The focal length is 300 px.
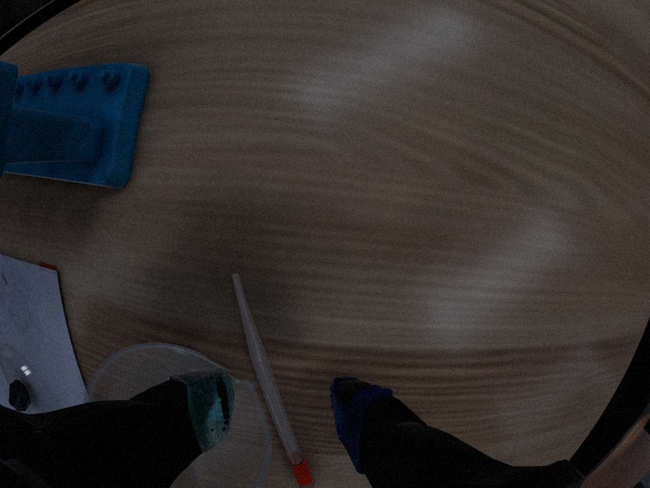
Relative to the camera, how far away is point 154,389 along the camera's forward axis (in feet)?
0.226

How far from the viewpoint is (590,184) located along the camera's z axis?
0.350 feet

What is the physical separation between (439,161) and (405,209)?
23 millimetres

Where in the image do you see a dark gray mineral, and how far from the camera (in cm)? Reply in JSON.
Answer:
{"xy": [23, 388], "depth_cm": 12.9}

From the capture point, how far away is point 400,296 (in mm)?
119

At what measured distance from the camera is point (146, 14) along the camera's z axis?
0.292 ft

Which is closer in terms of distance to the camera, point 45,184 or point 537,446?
point 45,184

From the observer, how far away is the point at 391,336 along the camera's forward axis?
123 mm

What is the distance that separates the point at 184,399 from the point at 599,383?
0.268 metres

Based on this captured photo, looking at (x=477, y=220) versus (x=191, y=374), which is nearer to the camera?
(x=191, y=374)

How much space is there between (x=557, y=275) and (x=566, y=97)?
0.292ft

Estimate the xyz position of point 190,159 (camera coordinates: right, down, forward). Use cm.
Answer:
(-5.3, -3.4, 10.6)

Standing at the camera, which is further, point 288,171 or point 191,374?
point 288,171

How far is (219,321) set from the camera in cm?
12.2

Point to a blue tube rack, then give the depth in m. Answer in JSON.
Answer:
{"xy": [93, 103], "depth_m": 0.087}

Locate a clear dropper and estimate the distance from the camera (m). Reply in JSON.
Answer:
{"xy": [287, 441], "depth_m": 0.128}

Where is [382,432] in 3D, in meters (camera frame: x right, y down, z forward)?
(0.014, 0.047, 0.063)

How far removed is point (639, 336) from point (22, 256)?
0.447m

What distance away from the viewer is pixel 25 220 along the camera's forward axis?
0.362ft

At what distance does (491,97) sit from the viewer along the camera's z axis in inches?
3.92
